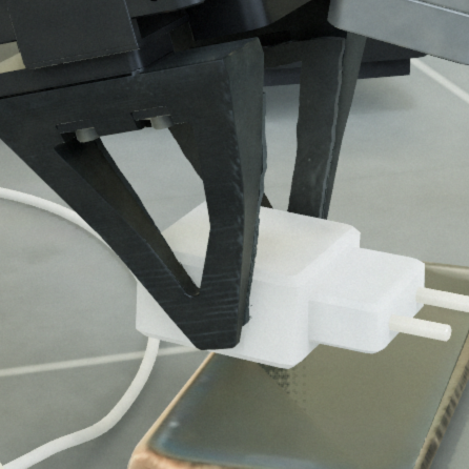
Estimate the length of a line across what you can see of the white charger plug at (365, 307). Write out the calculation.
Real size: about 5.0 cm
Edge pixels: (252, 281), (451, 328)
Size in the image = sqrt((451 - 252)^2 + (328 - 281)^2) = 204 px
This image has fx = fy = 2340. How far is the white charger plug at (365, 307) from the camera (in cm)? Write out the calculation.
Distance = focal length * real size / size in the image = 2340 * 5.0 / 204 = 57.4 cm
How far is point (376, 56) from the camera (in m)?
0.916
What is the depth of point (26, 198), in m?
0.823
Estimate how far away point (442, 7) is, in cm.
52.5
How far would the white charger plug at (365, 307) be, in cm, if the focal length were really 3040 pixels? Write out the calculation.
Distance = focal length * real size / size in the image = 3040 * 5.0 / 204 = 74.5 cm
